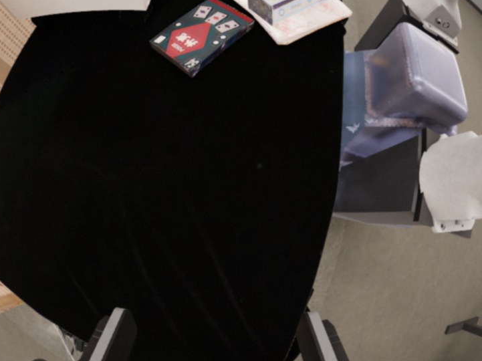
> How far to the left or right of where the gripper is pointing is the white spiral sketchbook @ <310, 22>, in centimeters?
Right by 15.8 centimeters.
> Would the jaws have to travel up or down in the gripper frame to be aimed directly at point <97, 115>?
Up.
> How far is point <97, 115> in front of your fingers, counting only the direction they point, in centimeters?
24.4 centimeters.
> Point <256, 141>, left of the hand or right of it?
Right.
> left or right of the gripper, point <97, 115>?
Left.
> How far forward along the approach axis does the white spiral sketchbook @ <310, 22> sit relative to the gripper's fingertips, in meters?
0.312 meters.
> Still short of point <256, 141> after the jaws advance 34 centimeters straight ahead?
No.
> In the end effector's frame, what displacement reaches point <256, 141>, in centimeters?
Right by 4.7 centimeters, up by 5.7 centimeters and forward by 22.5 centimeters.
